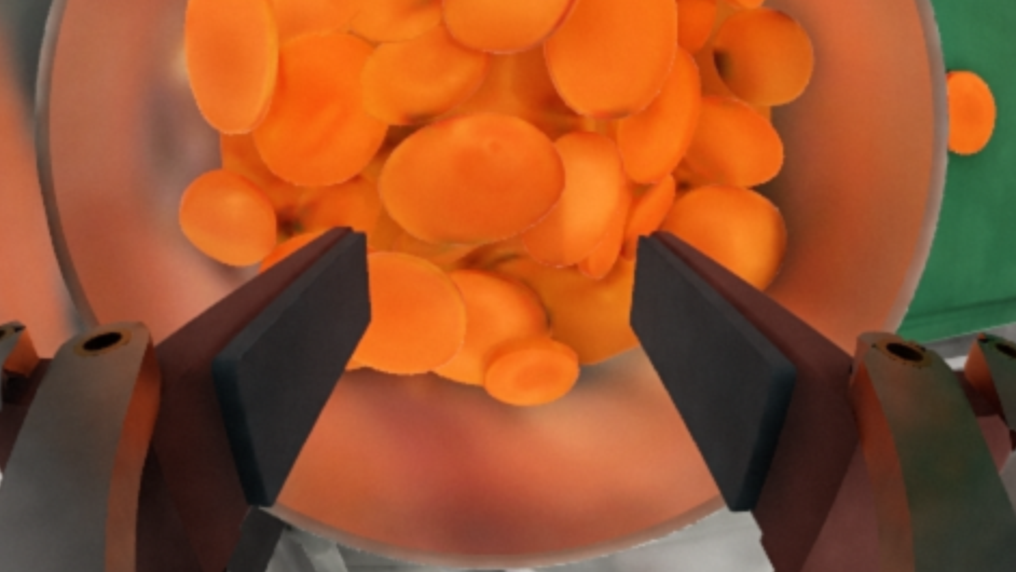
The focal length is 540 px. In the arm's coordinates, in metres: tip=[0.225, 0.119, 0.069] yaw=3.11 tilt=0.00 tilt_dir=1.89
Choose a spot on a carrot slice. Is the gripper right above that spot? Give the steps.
Carrot slice: at (479, 188)
Going straight down, the gripper lands at: (499, 225)
Offset right in the image ≈ -0.005 m
Offset up in the image ≈ 0.015 m
Image right, in the arm's axes = (cos(yaw), sin(yaw)) = (cos(3.11), sin(3.11)) = (-1.000, 0.032)
Image up, in the arm's axes = (-sin(yaw), cos(yaw)) = (-0.032, -1.000)
Move = offset right × image right + offset up × image up = -0.005 × (-1.000, 0.032) + 0.015 × (-0.032, -1.000) = (0.005, -0.015) m
Target = tip + move = (0.225, 0.119) + (0.005, -0.015) = (0.230, 0.104) m
Distance to move = √(0.005² + (-0.015)²) = 0.016 m
Lined up (within 0.02 m)? 0.016 < 0.02, so yes
